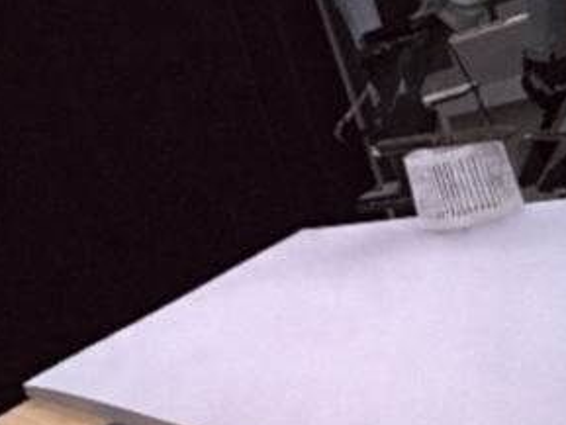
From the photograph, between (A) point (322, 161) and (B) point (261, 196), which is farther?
(A) point (322, 161)

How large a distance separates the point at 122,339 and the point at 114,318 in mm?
861

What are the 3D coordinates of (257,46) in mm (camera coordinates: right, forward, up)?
(-74, 2097, 489)

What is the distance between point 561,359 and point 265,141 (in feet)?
5.33

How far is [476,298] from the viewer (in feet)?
2.04

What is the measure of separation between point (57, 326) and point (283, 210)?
27.97 inches

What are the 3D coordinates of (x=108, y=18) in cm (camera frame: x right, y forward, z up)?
(-43.5, 179.2, 48.5)

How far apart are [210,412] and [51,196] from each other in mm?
1192

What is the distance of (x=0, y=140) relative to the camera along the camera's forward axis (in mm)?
1611

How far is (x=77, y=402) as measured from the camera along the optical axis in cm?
74.8

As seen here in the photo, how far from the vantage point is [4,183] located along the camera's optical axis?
1614 millimetres

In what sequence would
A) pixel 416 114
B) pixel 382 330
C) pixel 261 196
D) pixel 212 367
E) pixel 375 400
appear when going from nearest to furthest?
pixel 375 400 < pixel 382 330 < pixel 212 367 < pixel 416 114 < pixel 261 196

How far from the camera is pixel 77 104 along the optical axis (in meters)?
1.73

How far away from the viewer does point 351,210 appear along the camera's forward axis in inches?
89.33

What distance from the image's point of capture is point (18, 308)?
63.54 inches

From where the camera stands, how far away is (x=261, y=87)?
2.10 meters
